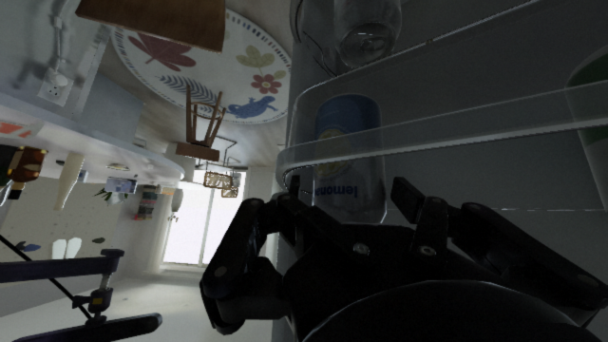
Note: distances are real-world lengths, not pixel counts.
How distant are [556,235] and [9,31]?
1.268 m

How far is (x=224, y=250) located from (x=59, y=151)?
5.114 feet

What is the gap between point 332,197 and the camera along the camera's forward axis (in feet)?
0.483

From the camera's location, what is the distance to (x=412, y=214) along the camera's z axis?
0.425ft

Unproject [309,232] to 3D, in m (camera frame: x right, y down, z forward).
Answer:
(0.003, 0.032, 0.097)

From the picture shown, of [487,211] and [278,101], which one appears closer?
[487,211]

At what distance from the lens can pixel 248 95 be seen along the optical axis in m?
1.911

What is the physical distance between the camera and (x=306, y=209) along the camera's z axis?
97 mm

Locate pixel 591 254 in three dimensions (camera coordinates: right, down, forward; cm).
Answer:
(20.6, 6.0, 13.5)

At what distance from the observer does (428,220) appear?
91 millimetres

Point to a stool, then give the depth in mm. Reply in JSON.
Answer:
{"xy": [210, 155], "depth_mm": 1736}

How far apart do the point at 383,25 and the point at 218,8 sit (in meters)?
0.618

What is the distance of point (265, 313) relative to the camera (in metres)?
0.069

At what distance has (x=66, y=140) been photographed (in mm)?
816

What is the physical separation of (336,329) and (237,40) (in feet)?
5.435

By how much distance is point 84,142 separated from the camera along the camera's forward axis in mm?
829

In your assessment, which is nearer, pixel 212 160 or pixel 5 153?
pixel 5 153

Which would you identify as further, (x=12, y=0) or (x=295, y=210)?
(x=12, y=0)
